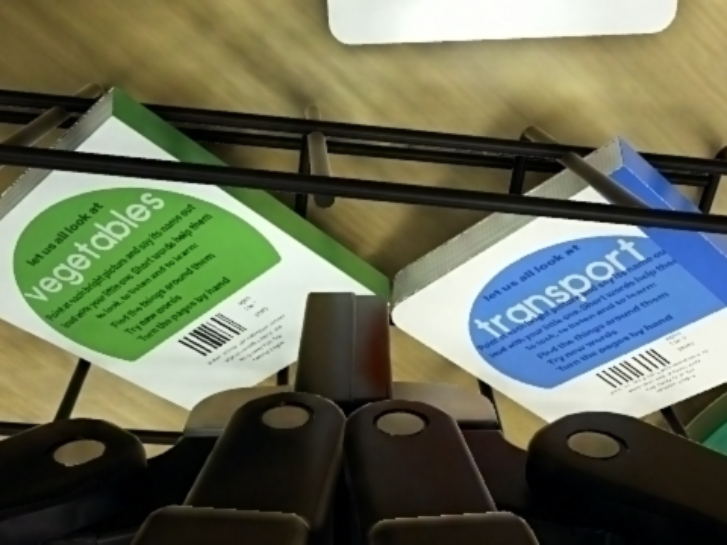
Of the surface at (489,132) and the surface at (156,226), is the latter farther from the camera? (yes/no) no
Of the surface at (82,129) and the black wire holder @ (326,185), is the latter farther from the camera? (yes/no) no
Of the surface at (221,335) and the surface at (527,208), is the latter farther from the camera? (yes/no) no
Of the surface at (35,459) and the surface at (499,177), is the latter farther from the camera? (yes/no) yes
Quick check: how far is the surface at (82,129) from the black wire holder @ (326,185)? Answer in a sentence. Going straight from the surface at (82,129) to the black wire holder @ (326,185) covers 0.081 m.
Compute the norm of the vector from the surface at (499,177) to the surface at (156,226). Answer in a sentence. In the real scene, the surface at (499,177) and the surface at (156,226) are separated by 0.114 m, point to point.
